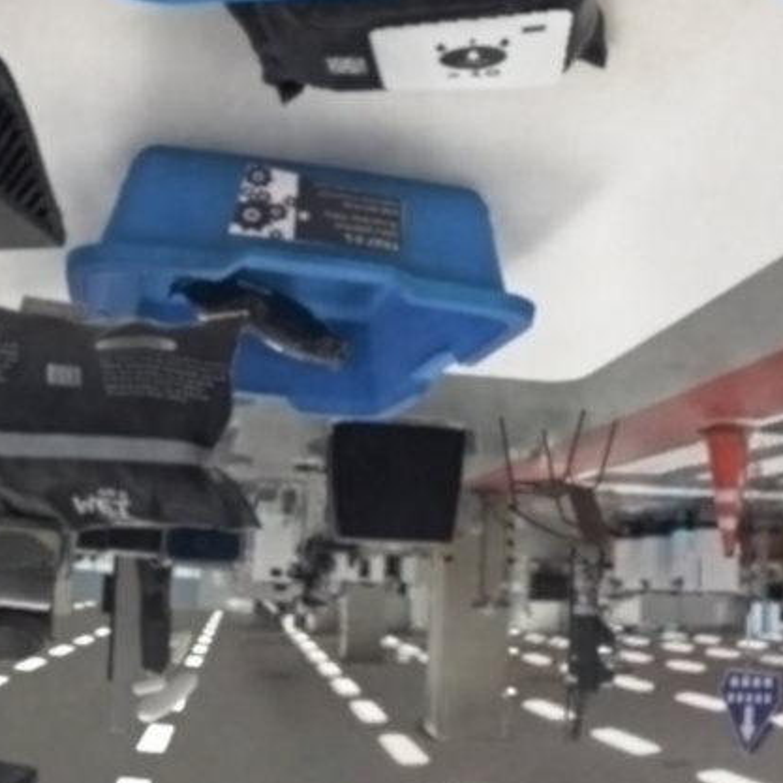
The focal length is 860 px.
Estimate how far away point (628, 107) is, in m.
0.360
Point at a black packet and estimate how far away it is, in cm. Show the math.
Pixel: (312, 333)
Opposite edges: (187, 280), (350, 347)
Size in the image = √((350 - 187)² + (347 - 280)²) = 176 px
Real size ≈ 12.0 cm
Depth = focal length × real size / size in the image = 860 × 12.0 / 176 = 58.6 cm
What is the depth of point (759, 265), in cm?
53.0
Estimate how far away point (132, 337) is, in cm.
28.4
